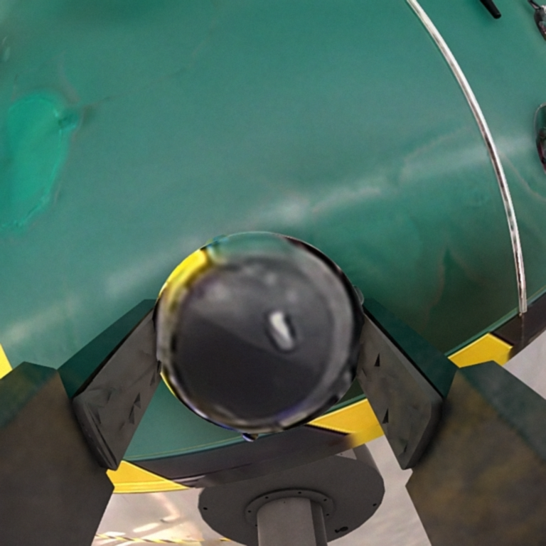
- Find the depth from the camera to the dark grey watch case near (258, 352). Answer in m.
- 0.057 metres
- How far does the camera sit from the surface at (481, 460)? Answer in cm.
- 2.0 centimetres
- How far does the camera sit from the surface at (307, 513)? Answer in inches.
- 20.3 inches
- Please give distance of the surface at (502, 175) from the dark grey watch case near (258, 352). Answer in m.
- 0.100 metres
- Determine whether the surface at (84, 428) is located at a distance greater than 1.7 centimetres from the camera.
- yes
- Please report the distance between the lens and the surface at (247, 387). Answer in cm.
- 5.8 centimetres
